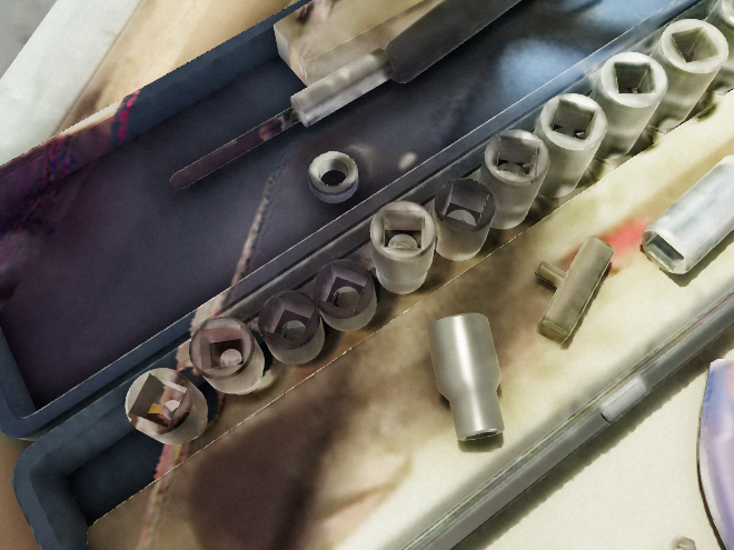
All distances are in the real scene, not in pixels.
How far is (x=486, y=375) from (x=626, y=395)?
4.8 centimetres

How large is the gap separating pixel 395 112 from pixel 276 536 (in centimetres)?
17.0

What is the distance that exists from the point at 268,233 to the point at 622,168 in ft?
0.453

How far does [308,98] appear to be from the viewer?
0.282 m

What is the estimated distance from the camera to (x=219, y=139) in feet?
0.971

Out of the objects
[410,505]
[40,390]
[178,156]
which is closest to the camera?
[410,505]

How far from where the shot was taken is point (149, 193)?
28.7 cm

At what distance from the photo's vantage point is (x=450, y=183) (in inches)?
10.04

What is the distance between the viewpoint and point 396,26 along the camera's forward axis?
301 millimetres

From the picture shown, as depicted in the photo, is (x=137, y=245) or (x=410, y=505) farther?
(x=137, y=245)

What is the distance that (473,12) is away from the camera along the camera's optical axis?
0.296 metres

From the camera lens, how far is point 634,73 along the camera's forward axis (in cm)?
26.7

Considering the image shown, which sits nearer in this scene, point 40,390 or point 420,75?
point 40,390

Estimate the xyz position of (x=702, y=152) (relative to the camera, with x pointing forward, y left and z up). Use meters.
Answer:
(0.276, -0.130, 0.047)

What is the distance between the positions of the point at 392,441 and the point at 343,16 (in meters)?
0.170

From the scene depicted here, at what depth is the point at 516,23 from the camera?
31.5cm

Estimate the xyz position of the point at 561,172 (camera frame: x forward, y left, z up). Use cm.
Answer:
(26.4, -7.1, 3.8)
